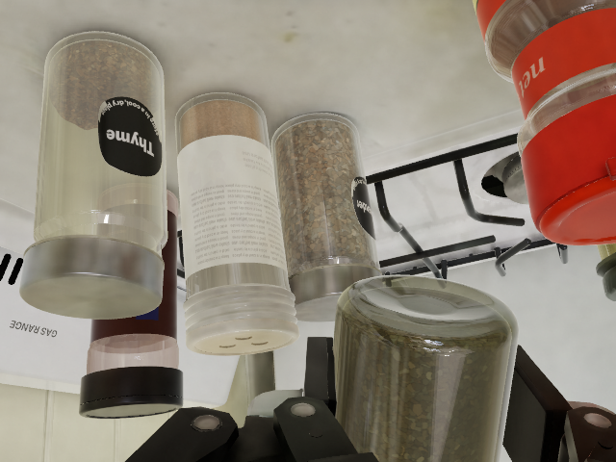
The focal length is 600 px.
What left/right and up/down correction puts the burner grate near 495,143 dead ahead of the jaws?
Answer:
9.9 centimetres right; 4.1 centimetres up.
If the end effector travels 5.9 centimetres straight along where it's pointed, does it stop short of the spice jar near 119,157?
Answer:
No.
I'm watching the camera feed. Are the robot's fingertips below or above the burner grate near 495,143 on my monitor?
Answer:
Below.
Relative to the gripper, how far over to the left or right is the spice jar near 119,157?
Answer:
9.1 centimetres left.
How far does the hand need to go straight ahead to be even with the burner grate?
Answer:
25.6 centimetres.
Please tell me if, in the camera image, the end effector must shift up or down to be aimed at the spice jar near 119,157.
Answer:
Up.
